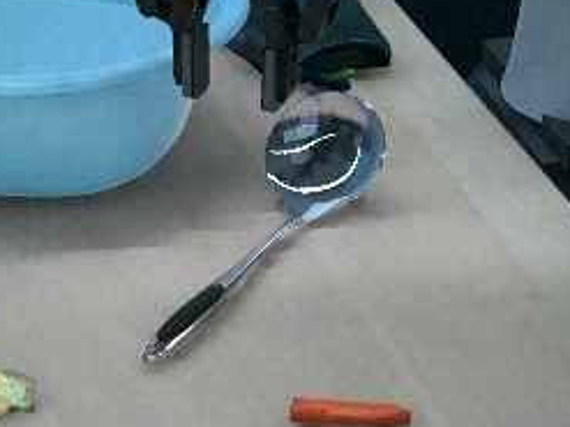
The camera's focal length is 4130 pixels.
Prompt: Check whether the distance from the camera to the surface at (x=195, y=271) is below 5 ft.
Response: nope

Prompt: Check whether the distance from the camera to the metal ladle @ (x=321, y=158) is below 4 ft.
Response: nope

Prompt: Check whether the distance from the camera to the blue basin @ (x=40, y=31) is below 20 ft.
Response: yep

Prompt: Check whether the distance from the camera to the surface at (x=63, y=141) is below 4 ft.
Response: nope

